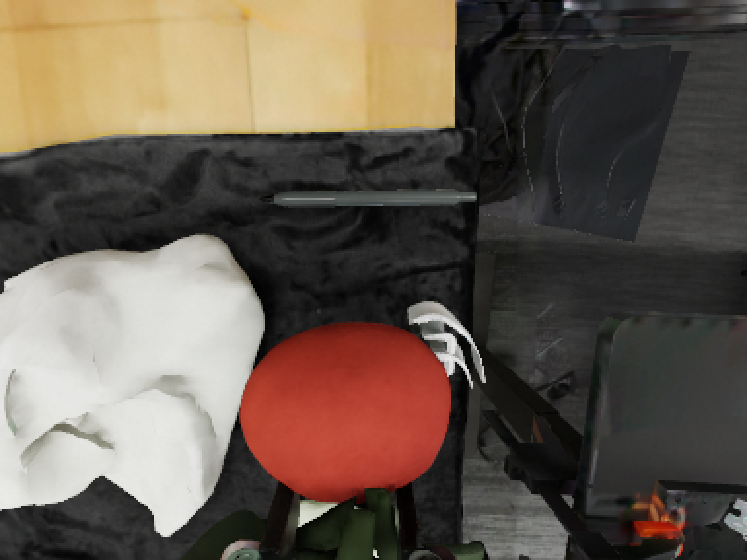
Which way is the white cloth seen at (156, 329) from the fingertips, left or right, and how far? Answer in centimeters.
left: 11.0cm

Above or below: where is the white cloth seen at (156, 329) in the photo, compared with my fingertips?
above

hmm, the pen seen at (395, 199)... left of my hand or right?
right

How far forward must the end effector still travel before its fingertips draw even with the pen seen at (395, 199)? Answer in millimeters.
101mm

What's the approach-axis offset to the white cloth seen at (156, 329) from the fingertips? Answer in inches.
2.4in

